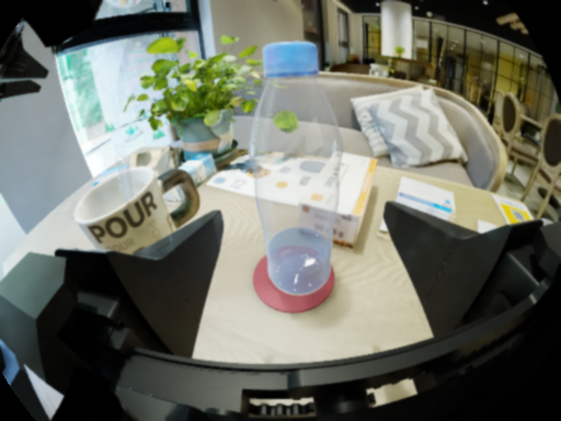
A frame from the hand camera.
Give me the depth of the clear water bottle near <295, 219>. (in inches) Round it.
6

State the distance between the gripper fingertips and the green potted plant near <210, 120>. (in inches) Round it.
14

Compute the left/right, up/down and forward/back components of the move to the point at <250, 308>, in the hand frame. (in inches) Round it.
left: 2, then down: 5, then forward: 2

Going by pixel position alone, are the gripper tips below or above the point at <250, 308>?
above

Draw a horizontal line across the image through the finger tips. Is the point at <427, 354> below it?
yes

